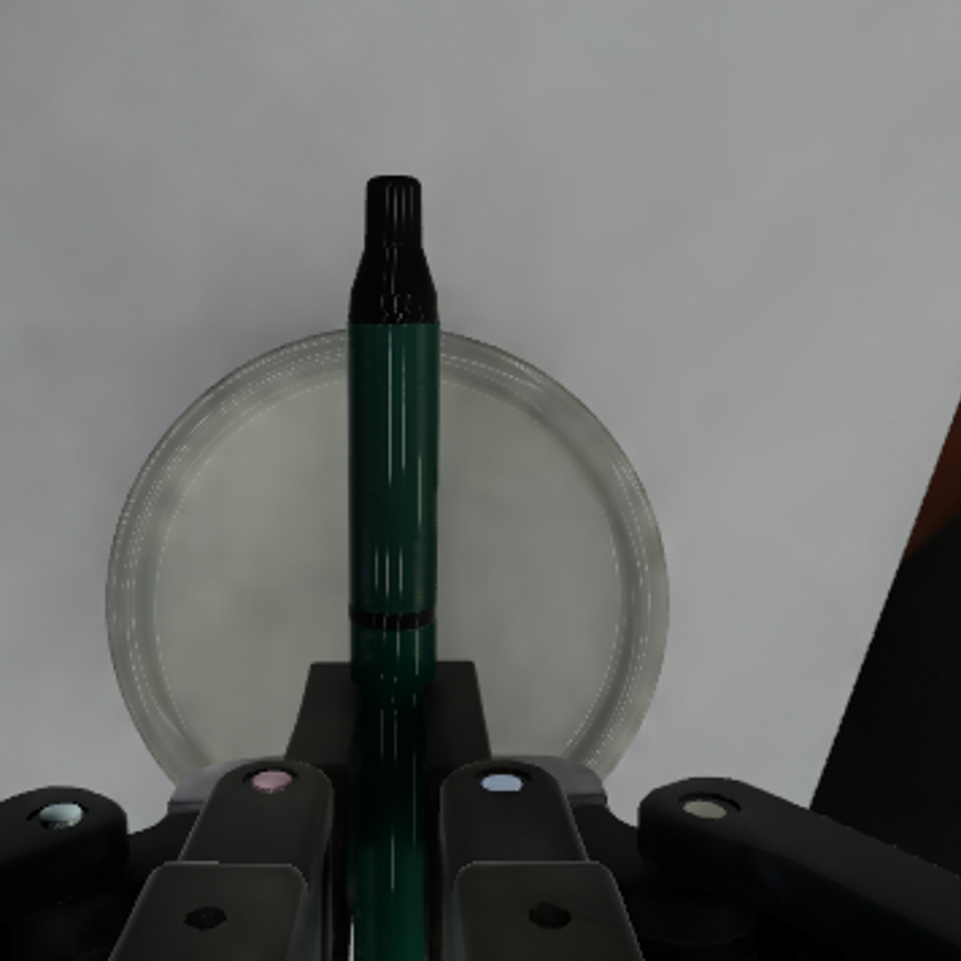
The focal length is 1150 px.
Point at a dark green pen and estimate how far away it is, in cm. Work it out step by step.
Position in the image: (395, 298)
Edges: (392, 176), (392, 631)
Apparent size = 631 - 176 = 455 px
Actual size: about 5.6 cm
Depth = focal length * actual size / apparent size = 1150 * 5.6 / 455 = 14.2 cm
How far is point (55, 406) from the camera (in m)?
0.303
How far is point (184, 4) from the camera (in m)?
0.298
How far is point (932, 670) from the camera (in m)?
0.973
